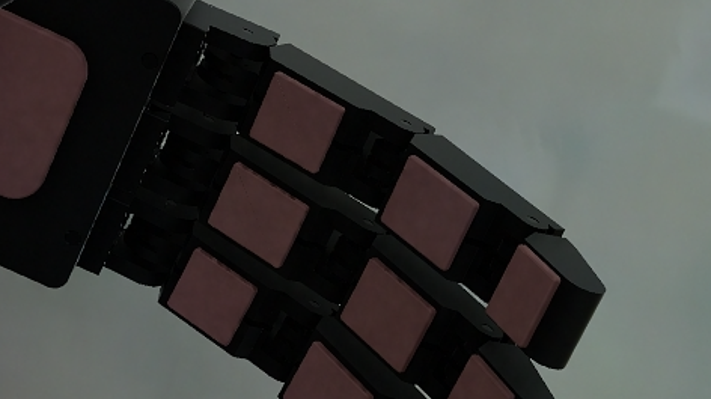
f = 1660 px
### what is distance of the spot at (265, 354) to the camera
No need to be exact. Tell me briefly.
0.55 metres.

### If I'm looking through this camera, how far away is the spot at (154, 118)? No need to be exact. Tell me briefly.
Roughly 0.53 metres from the viewpoint.

### Give me the range from the camera to the spot at (9, 146). No need to be exact. Tell me briefly.
Maybe 0.52 metres.

### Give me the range from the camera to the spot at (390, 130). No need to be exact. Tell me briefly.
Around 0.51 metres.

### What distance separates the spot at (39, 97) from the camera? No need to be exact. Answer in a sentence.
The depth is 0.52 metres.

### Check: the spot at (425, 319) nearer than 0.3 metres to camera?
No.

